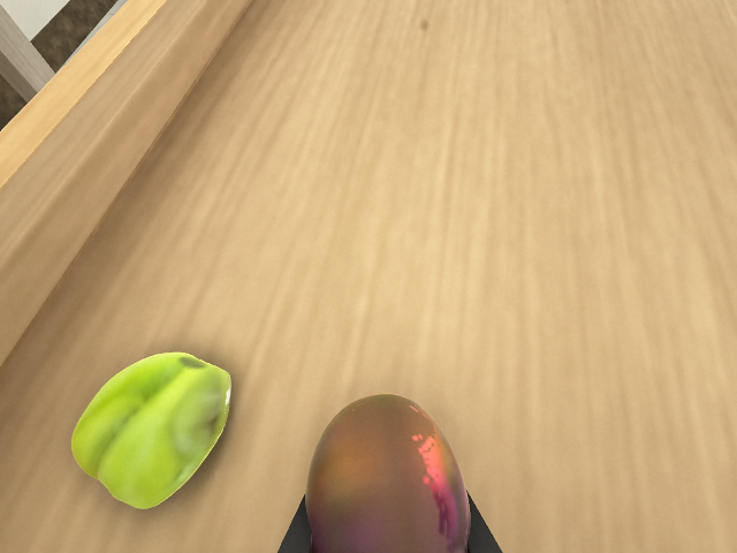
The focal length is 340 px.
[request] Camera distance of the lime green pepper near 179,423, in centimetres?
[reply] Somewhere near 11.4 cm.
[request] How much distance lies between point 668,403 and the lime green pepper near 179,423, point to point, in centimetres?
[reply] Looks like 18.7 cm.
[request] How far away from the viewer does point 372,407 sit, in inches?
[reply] Roughly 3.3 in.
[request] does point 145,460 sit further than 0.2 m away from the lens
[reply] no
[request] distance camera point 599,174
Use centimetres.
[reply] 19.4 cm.
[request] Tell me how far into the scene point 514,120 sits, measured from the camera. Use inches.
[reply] About 8.4 in from the camera.
